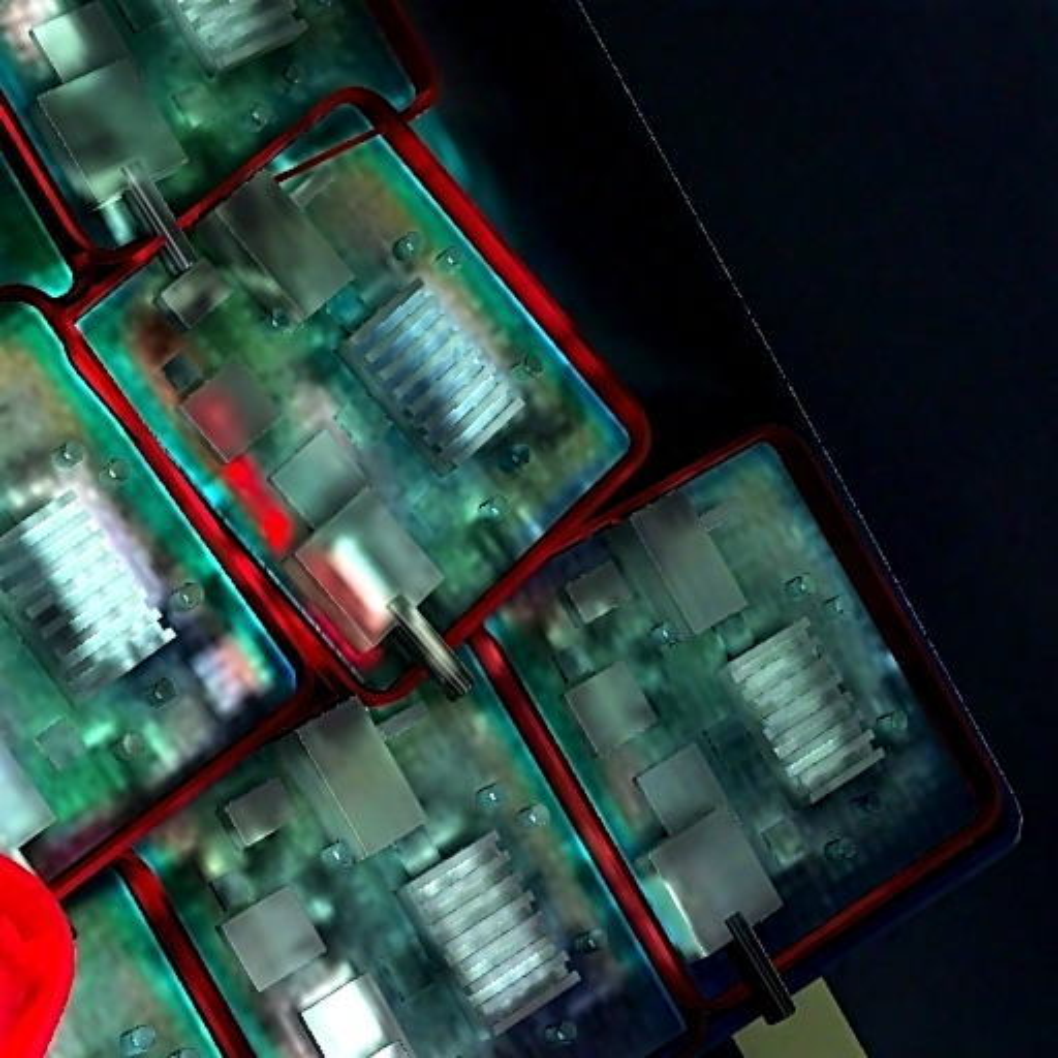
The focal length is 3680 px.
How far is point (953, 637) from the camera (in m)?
1.593
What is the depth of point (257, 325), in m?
0.943
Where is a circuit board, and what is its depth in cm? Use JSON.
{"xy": [432, 383], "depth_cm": 95.8}
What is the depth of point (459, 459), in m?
0.950
